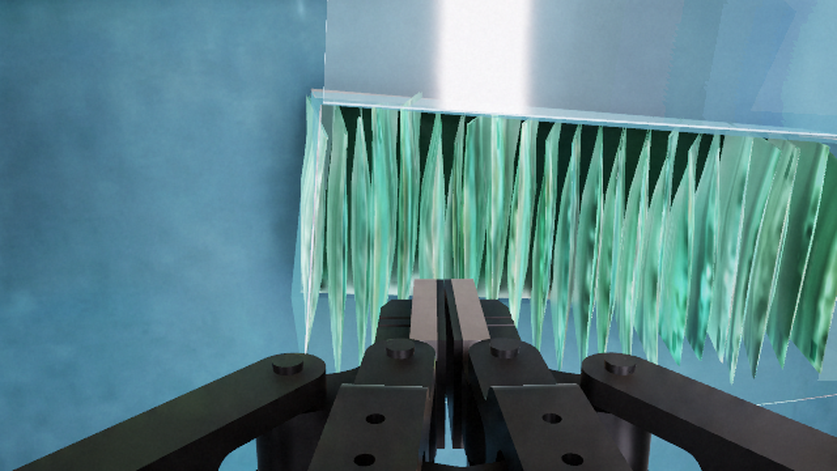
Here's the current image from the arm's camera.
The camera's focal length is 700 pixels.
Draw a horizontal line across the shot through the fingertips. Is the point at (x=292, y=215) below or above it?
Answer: above
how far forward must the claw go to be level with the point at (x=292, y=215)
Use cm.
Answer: roughly 16 centimetres
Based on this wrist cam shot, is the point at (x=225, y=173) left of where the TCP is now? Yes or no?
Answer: yes
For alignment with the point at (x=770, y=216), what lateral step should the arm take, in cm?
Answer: right: 13 centimetres
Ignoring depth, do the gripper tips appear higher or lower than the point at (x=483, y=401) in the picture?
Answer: higher
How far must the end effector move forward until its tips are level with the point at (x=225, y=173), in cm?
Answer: roughly 15 centimetres
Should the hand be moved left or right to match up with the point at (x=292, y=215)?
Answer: left
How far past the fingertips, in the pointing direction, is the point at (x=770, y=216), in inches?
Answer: roughly 5 inches
